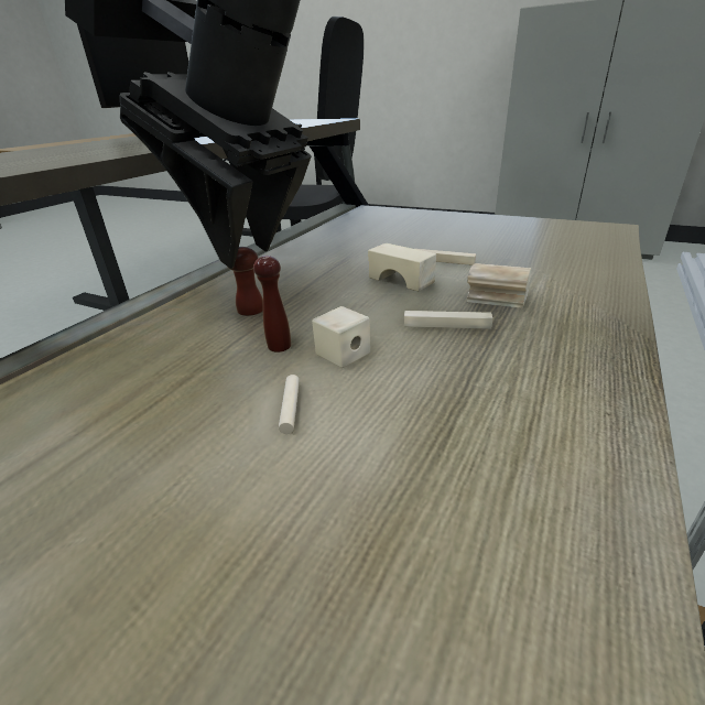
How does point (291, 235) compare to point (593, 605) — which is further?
point (291, 235)

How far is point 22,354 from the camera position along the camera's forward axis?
0.343 m

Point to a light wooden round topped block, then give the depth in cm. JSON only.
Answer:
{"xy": [499, 286], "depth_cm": 37.8}

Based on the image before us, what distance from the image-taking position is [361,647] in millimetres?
153

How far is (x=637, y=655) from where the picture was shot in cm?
14.7

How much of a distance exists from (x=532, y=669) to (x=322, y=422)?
0.151 m

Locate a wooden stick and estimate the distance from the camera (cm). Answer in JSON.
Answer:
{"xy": [418, 322], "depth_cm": 35.2}

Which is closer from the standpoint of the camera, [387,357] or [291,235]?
[387,357]

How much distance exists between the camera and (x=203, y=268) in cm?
49.8

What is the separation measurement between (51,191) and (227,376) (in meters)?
0.175

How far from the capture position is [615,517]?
0.194 m

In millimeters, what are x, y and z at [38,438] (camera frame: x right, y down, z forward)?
(-183, 50, 255)

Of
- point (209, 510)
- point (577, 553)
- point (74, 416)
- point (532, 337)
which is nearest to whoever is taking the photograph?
point (577, 553)

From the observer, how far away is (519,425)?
24.8 centimetres

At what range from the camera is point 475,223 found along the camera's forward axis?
0.612 metres

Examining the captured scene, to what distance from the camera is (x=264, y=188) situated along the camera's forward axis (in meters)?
0.352

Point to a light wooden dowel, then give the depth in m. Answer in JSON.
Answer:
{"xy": [293, 383], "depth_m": 0.278}

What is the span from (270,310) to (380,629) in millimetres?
213

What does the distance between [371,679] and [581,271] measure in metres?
0.418

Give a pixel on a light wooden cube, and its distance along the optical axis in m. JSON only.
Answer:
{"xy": [351, 332], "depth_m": 0.299}

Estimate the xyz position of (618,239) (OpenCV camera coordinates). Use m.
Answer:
(0.318, -0.135, 0.524)
